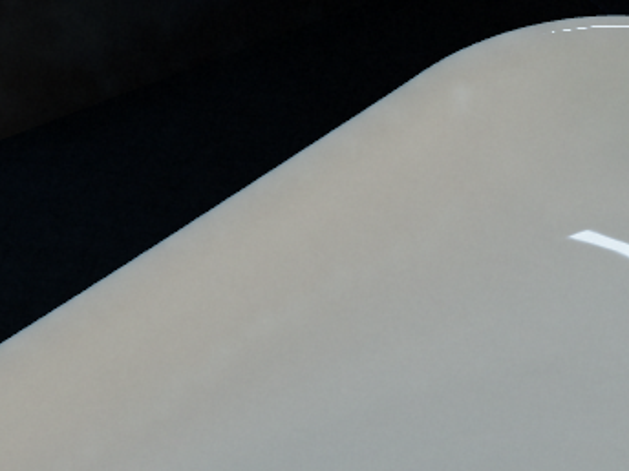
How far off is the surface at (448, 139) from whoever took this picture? roughly 16.3 inches
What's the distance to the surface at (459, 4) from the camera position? roughly 32.0 inches
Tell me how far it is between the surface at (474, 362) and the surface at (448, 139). roughly 1.2 inches
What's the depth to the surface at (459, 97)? roughly 16.3 inches
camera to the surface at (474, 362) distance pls roughly 15.9 inches
